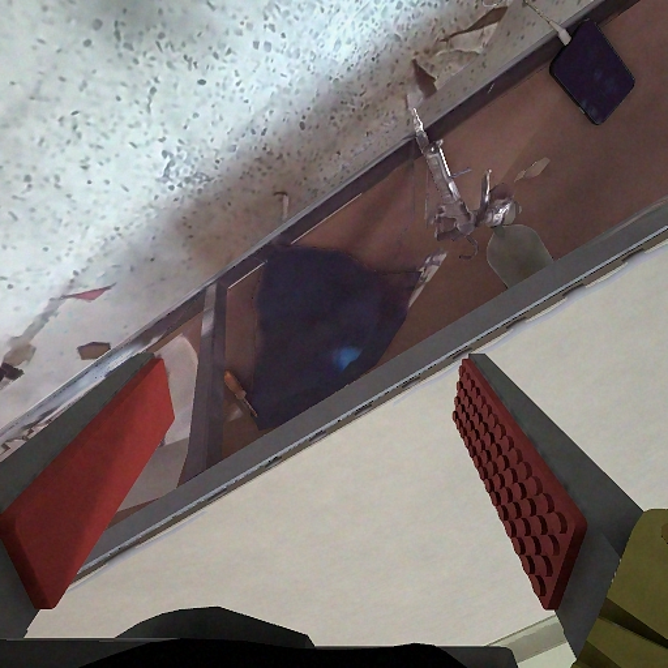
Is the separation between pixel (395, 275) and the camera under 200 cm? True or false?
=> true
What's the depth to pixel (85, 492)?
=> 7.5 cm
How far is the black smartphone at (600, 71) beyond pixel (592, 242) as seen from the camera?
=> 28.7 cm
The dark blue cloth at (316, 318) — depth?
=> 73.1 cm
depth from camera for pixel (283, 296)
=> 69.3 cm
